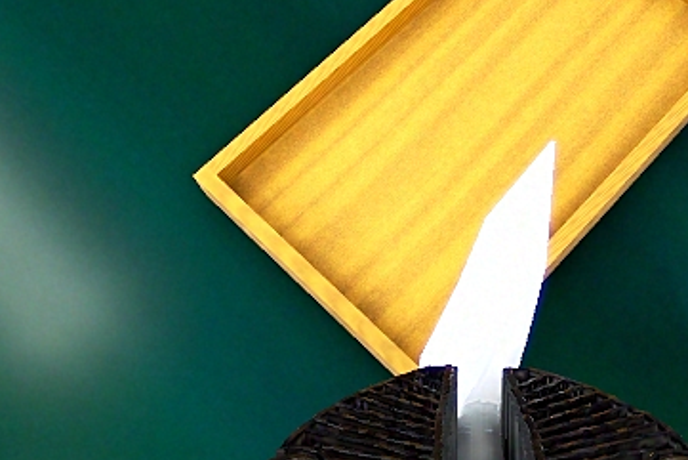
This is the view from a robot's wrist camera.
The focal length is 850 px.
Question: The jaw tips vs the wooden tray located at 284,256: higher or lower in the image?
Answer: lower

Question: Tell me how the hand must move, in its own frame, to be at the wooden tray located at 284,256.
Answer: left: 8.7 cm, then down: 1.4 cm, then forward: 23.7 cm

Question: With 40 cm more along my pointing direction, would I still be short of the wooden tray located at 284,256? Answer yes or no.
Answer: no

